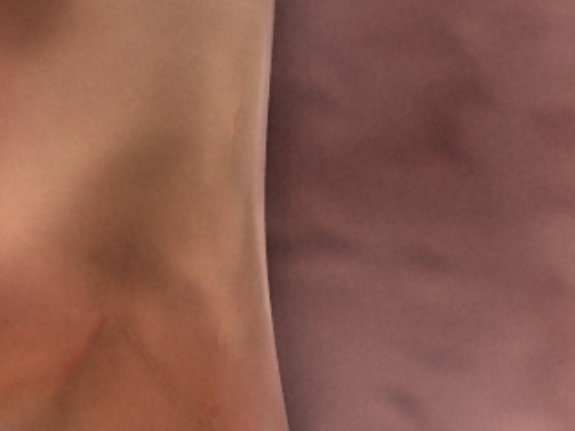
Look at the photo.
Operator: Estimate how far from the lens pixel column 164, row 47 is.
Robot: 0.115 m.
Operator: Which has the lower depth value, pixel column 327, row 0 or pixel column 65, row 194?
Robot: Pixel column 65, row 194.
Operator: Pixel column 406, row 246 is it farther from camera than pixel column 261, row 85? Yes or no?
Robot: Yes.
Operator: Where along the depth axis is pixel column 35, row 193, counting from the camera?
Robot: 0.109 m.
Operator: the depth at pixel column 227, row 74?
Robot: 0.121 m.
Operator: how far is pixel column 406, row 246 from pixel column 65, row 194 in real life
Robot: 0.055 m.
